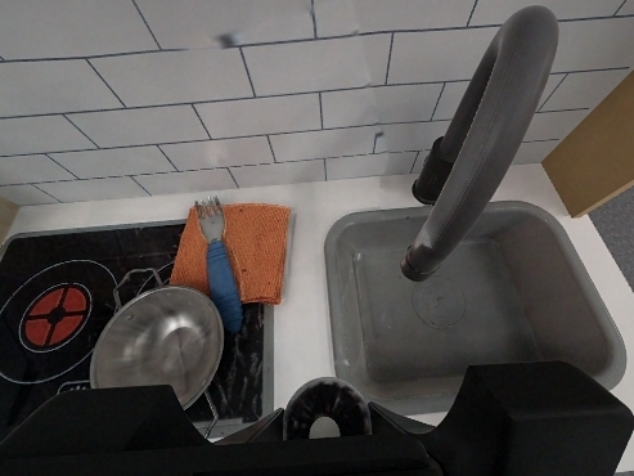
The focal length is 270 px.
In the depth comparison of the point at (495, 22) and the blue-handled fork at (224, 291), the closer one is the point at (495, 22).
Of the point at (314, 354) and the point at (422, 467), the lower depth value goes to the point at (422, 467).
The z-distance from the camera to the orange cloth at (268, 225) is 271 mm.
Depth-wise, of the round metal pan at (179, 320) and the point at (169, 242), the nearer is the round metal pan at (179, 320).
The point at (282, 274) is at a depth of 252 mm.
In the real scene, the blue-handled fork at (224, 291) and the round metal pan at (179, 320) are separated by 50 mm, point to point.
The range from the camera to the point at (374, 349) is 285 mm.
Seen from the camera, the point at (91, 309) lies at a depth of 257 mm.
